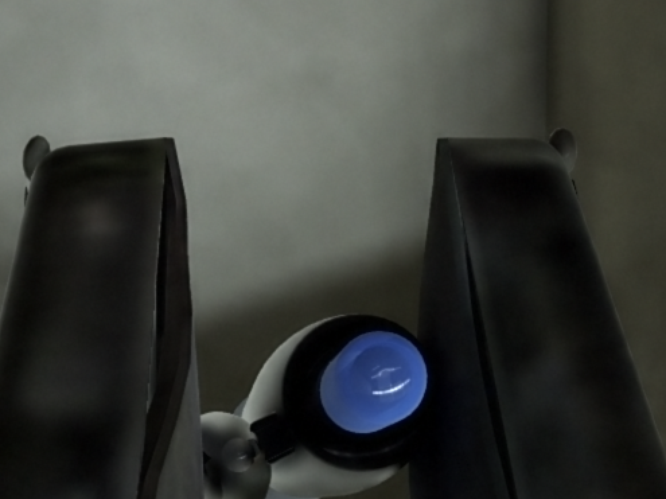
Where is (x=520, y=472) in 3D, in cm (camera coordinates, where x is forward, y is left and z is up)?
(6.5, -0.7, -0.9)

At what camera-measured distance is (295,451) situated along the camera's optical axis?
0.085 m

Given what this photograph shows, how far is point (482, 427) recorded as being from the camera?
0.068m

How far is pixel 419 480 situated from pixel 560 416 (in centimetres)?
2.3

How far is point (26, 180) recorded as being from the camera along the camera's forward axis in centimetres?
20.2

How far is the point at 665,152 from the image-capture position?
0.674ft

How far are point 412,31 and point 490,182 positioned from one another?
0.137 m

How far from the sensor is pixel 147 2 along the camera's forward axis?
0.641 feet

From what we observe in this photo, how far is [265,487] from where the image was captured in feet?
0.286

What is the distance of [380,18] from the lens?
0.694ft

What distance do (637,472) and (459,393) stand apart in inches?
0.41

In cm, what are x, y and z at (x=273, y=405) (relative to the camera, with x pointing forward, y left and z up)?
(8.5, 0.3, -0.8)

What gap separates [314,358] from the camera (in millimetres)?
82

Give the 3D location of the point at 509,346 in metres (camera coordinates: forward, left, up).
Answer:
(0.071, -0.008, -0.004)

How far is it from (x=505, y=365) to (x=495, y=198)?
1.2 cm

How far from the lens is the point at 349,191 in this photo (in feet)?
0.740
